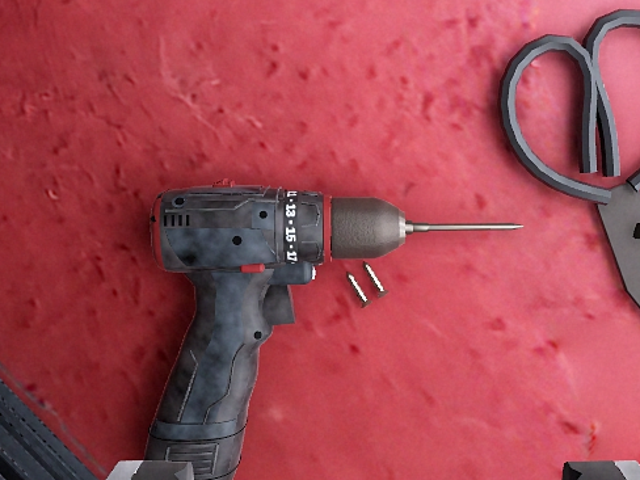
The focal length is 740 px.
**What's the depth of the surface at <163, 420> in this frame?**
42.7 cm

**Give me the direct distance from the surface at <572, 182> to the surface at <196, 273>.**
22.3 cm

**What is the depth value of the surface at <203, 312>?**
42.1 cm

